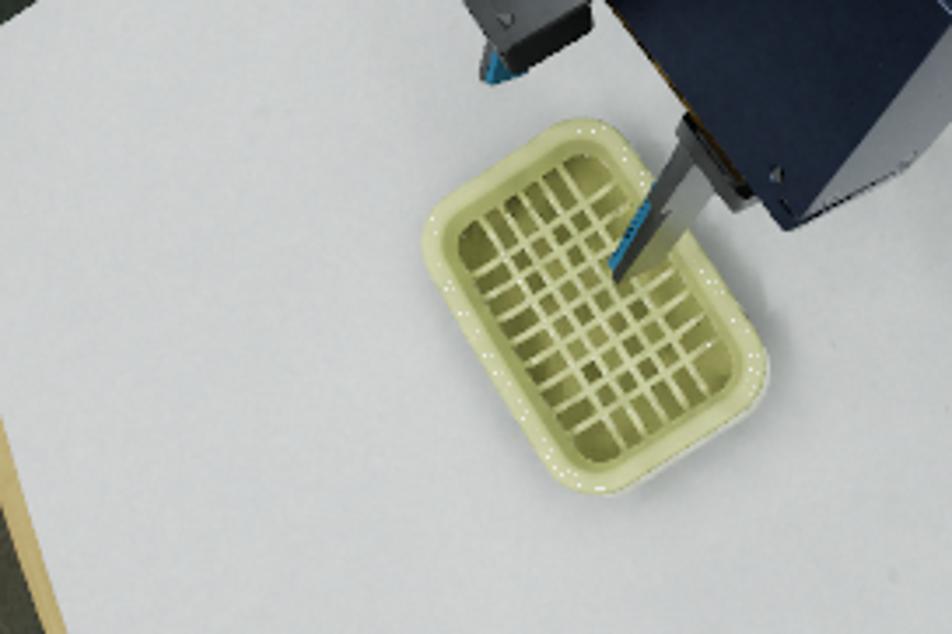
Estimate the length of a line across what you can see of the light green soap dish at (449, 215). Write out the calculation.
Physical span ~ 12.3 cm
Opposite edges: (495, 164), (688, 454)
Apparent span = sqrt((688 - 495)**2 + (454 - 164)**2) = 348 px
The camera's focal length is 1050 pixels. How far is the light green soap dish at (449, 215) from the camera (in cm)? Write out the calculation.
Depth = focal length * physical span / apparent span = 1050 * 12.3 / 348 = 37.1 cm
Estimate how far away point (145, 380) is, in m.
0.427
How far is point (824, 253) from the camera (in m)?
0.379
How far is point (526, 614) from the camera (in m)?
0.371
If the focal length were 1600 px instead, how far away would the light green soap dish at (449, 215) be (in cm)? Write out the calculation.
Depth = focal length * physical span / apparent span = 1600 * 12.3 / 348 = 56.6 cm
